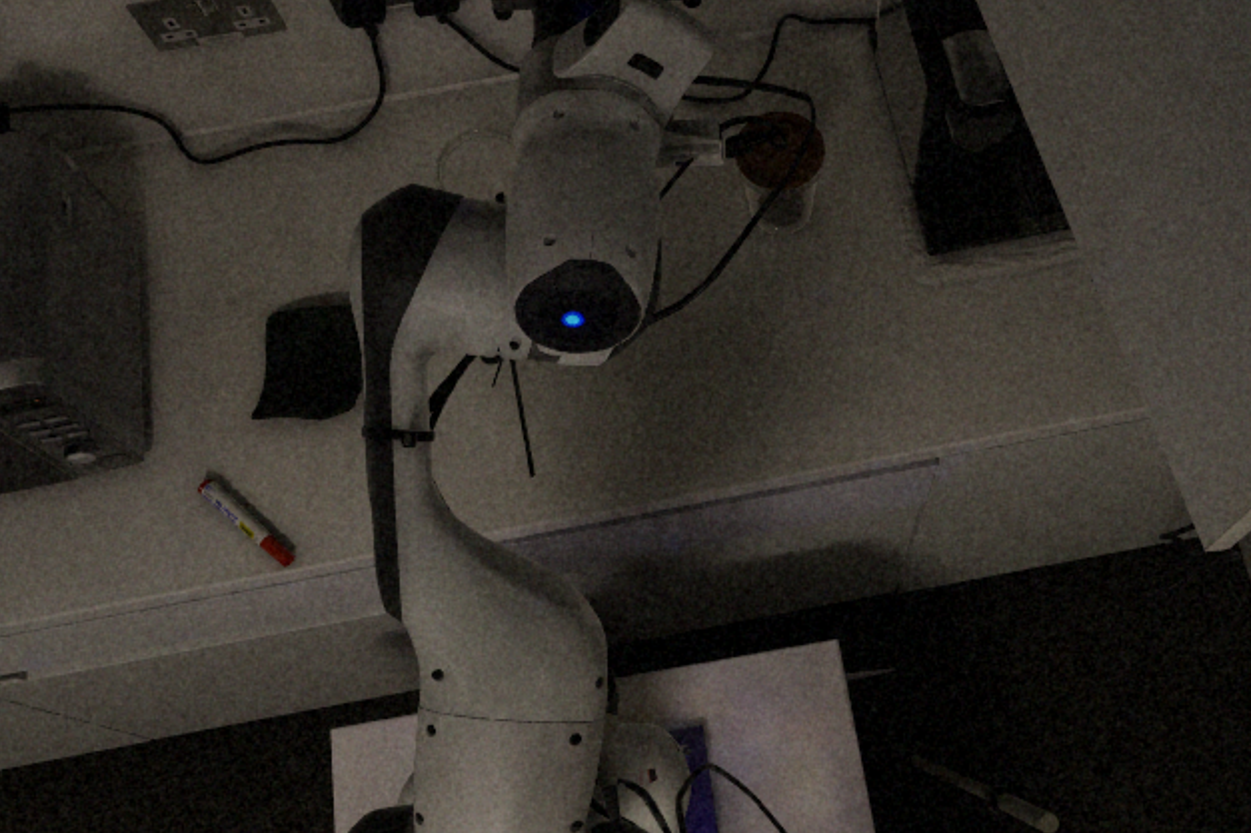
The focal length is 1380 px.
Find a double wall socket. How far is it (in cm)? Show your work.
Position in the image: (180, 24)
Edge pixels: (142, 28), (273, 6)
Size in pixels = √((273 − 142)² + (28 − 6)²) = 133 px
Actual size ≈ 14.4 cm
Depth = focal length × actual size ÷ size in pixels = 1380 × 14.4 ÷ 133 = 149.4 cm
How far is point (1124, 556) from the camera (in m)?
2.36
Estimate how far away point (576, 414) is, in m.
1.54
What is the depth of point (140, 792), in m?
2.26
